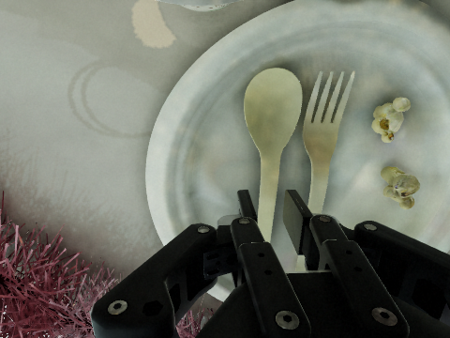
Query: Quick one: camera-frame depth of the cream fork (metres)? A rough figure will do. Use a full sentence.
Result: The camera is separated from the cream fork by 0.19 m.
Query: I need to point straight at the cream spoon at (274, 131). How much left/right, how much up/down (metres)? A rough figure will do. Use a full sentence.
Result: Getting the TCP in line with the cream spoon at (274, 131) takes 0.01 m right and 0.04 m up.
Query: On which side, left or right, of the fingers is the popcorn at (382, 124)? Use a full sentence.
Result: To reach the popcorn at (382, 124), the hand has to go right.
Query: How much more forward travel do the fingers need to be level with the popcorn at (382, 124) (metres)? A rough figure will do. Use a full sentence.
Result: Moving straight along its axis, the tool tip reaches the level of the popcorn at (382, 124) after 0.02 m.
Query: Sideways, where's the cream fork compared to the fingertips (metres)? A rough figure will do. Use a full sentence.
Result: For the fingers to line up with the cream fork, the hand should shift 0.04 m right.
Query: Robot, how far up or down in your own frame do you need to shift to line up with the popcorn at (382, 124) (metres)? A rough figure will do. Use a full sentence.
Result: To bring the jaws onto the popcorn at (382, 124) vertically in the wrist view, the gripper should travel 0.04 m up.
